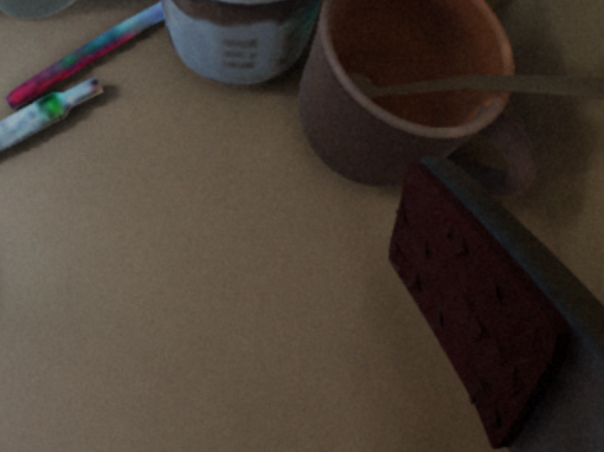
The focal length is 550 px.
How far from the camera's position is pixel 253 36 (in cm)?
24.9

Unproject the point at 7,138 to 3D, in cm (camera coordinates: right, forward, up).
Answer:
(-15.9, 26.8, 5.0)

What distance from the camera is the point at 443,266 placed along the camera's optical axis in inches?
2.71

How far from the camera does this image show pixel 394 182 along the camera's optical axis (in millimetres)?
286

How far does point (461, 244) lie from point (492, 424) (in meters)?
0.02

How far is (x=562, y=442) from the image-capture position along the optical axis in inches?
1.82

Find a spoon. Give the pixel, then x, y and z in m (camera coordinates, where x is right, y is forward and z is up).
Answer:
(572,86), at (0.113, 0.206, 0.057)

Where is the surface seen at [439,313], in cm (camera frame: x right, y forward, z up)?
(1.8, 6.9, -1.1)

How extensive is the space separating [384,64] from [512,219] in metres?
0.27

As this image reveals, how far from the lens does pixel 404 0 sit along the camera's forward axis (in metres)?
0.26

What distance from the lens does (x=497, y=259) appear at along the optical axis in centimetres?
5.8

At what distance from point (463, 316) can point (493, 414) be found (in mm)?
13

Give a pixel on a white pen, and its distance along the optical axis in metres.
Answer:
(14, 123), 0.267 metres

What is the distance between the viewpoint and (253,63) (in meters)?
0.27

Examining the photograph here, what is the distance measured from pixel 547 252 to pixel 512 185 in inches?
8.63

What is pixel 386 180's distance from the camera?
0.28m
